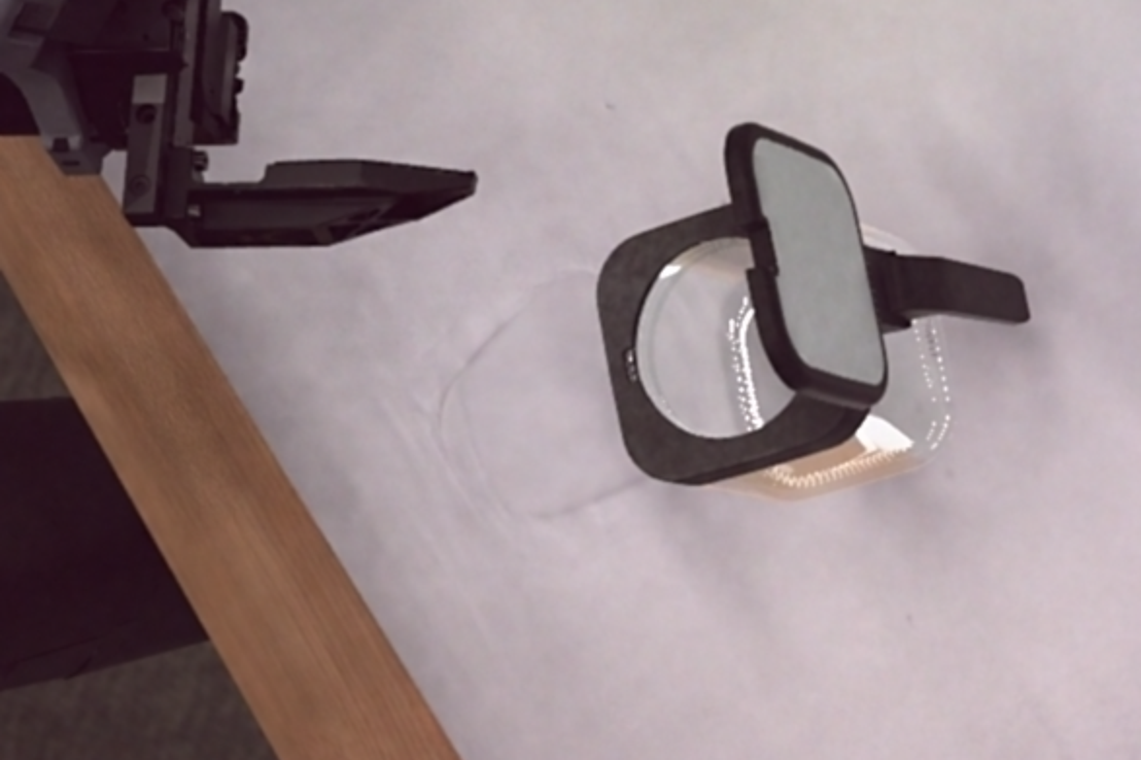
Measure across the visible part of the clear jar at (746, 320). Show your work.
Real span ≈ 11.3 cm
Edge pixels: (624, 241), (942, 447)
Span in the image = √((942 - 624)² + (447 - 241)²) = 379 px
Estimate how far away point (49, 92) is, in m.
0.945
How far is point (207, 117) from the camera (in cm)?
97.7
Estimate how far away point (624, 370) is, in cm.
103.8
